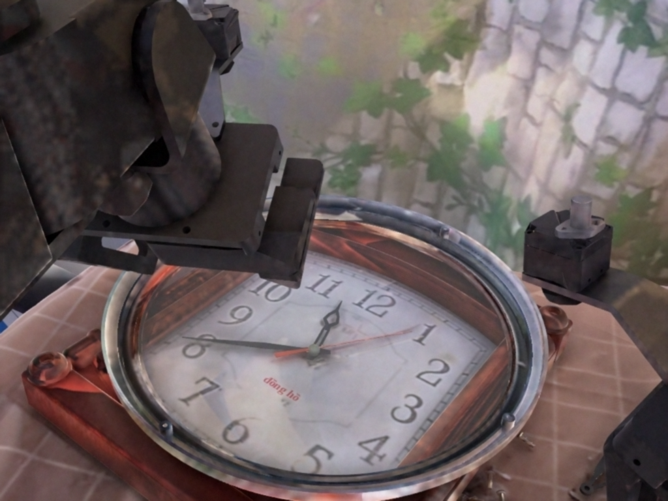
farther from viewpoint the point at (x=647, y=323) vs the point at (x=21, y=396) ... point at (x=21, y=396)
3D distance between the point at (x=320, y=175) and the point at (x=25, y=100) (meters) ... 0.180
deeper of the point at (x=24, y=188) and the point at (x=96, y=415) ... point at (x=96, y=415)
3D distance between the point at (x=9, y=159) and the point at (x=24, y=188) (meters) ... 0.010
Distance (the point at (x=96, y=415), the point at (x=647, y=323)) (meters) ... 0.313
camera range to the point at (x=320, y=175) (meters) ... 0.366
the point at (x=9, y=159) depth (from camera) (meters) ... 0.195
